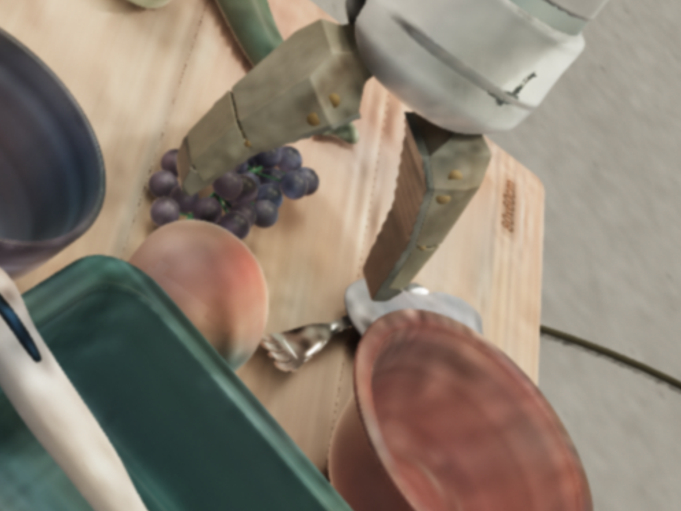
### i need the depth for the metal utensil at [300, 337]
39.8 inches.

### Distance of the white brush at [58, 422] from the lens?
29.2 inches.

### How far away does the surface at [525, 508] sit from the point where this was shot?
38.8 inches.

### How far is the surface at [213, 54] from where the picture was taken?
44.6 inches.

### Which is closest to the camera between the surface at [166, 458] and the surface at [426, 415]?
The surface at [166, 458].

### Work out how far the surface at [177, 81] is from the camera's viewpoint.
42.9 inches.

